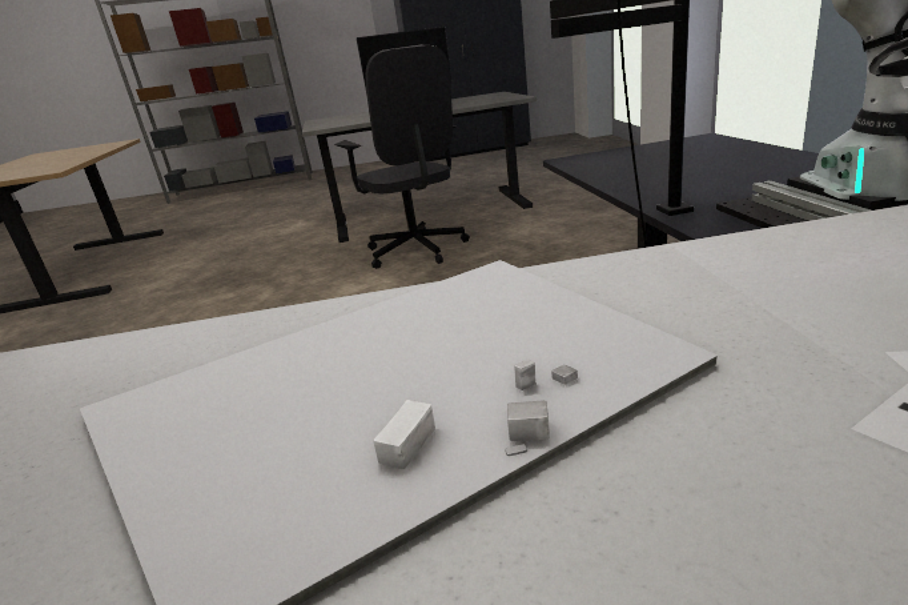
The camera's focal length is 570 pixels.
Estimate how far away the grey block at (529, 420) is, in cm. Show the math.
Actual size ~ 2.6 cm
Edge pixels: (507, 422), (548, 419)
Apparent size = sqrt((548 - 507)**2 + (422 - 419)**2) = 41 px
Distance from the camera = focal length * actual size / apparent size = 570 * 2.6 / 41 = 36.1 cm
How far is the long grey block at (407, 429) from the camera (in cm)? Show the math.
Actual size ~ 4.9 cm
Edge pixels: (382, 463), (428, 403)
Apparent size = sqrt((428 - 382)**2 + (463 - 403)**2) = 76 px
Distance from the camera = focal length * actual size / apparent size = 570 * 4.9 / 76 = 36.8 cm
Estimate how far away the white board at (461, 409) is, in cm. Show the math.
Actual size ~ 39.7 cm
Edge pixels: (130, 539), (662, 331)
Apparent size = sqrt((662 - 130)**2 + (539 - 331)**2) = 571 px
Distance from the camera = focal length * actual size / apparent size = 570 * 39.7 / 571 = 39.6 cm
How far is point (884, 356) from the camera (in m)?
0.421
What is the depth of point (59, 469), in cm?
41.5
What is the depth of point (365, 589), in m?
0.291
